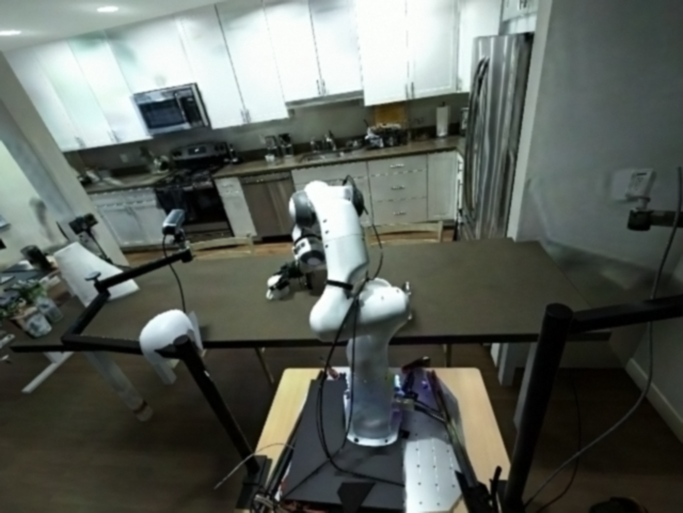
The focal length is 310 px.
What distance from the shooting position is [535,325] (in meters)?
1.06

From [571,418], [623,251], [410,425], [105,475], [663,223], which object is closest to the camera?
[663,223]

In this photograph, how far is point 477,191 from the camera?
1.91 meters

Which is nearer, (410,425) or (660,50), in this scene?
(410,425)

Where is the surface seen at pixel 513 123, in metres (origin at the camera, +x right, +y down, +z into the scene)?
(0.751, -0.579, 1.364)

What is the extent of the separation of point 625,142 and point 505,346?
1.10 m

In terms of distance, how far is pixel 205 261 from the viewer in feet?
6.00

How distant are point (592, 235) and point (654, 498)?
3.766ft

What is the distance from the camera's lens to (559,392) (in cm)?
178.6

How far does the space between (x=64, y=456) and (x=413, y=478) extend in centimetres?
228.2

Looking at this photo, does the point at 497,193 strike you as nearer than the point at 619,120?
No

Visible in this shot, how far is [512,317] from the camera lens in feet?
3.63

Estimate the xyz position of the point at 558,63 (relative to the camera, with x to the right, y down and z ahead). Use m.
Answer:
(0.777, -0.689, 1.121)

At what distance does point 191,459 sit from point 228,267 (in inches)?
43.91

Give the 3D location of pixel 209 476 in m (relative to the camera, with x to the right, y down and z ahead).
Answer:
(-0.711, 1.182, 1.688)

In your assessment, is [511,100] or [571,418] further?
[571,418]

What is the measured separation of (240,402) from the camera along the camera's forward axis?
2.05 m

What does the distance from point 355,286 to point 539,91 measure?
1.02 meters

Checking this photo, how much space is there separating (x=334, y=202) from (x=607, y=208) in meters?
1.32

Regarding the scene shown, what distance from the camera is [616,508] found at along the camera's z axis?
1310mm

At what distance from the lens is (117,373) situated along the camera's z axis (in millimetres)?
1839

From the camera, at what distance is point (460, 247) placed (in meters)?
1.54

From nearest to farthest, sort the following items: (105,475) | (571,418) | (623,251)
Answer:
(623,251) < (571,418) < (105,475)
